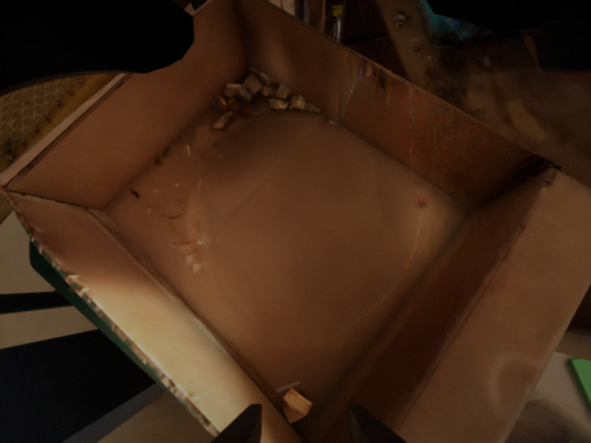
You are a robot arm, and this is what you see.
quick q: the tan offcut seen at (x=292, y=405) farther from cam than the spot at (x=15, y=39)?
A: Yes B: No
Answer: A
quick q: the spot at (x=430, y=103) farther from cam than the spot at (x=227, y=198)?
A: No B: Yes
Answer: A
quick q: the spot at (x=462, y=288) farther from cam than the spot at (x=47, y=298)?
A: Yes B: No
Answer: B
